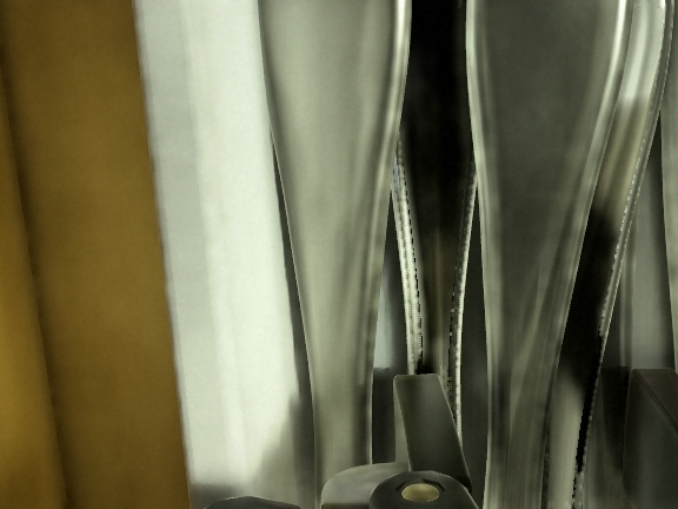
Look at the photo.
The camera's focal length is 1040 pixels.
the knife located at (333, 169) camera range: 16 centimetres
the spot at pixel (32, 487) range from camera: 16 centimetres
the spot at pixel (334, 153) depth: 15 centimetres
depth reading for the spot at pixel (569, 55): 14 centimetres
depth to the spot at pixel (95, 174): 17 centimetres
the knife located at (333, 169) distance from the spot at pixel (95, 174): 4 centimetres
